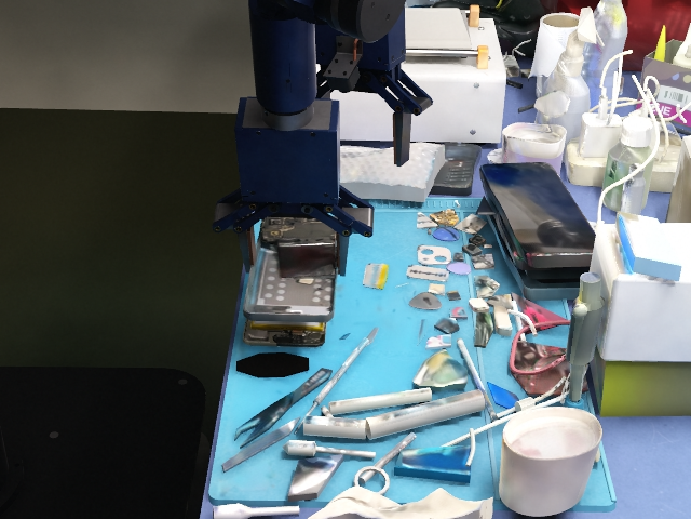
<question>Measure how far the white oval cylinder seen at (546, 462) and pixel (537, 52) are from each other. In m, please. Tell me briefly.</question>
<answer>I get 0.76 m.</answer>
<question>Measure how far the blue slab seen at (420, 465) and the flat blue shard seen at (505, 402) are from each other. In m, please. Tell me briefly.</question>
<answer>I get 0.12 m.</answer>
<question>Measure how far pixel (98, 294) and pixel (669, 413) are from each other. In m, please. Tell me briefly.</question>
<answer>I get 1.69 m.</answer>
<question>Measure how far pixel (284, 406) and pixel (52, 414) are from each other. In m, please. Tell me briefly.</question>
<answer>I get 0.67 m.</answer>
<question>Measure how far pixel (525, 55) and pixel (72, 256) are from each other. In m, please. Tell me briefly.</question>
<answer>I get 1.33 m.</answer>
<question>i need the depth for the flat blue shard seen at (505, 402)
In m, please. Tell me briefly.</question>
<answer>Maybe 1.00 m.</answer>
<question>What's the additional depth of pixel (669, 413) compared with the white oval cylinder seen at (546, 462), in m? Tell me briefly.</question>
<answer>Something like 0.13 m.</answer>
